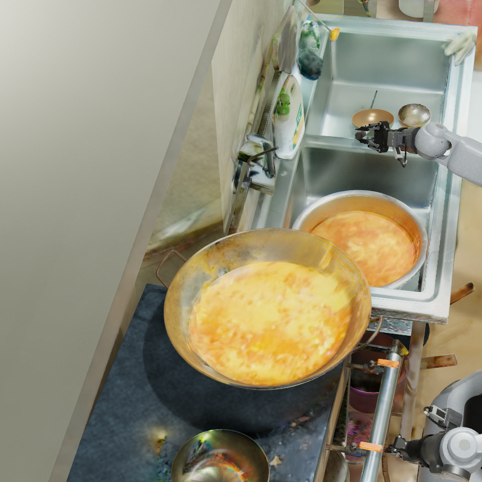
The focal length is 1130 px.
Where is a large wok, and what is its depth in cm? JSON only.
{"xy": [297, 282], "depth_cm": 288.0}
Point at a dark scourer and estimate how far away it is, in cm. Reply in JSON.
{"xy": [306, 62], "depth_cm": 360.0}
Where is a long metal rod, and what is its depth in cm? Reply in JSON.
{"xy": [387, 383], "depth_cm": 282.7}
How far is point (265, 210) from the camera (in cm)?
321.5
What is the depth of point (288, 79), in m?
3.245
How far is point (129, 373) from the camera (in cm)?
279.9
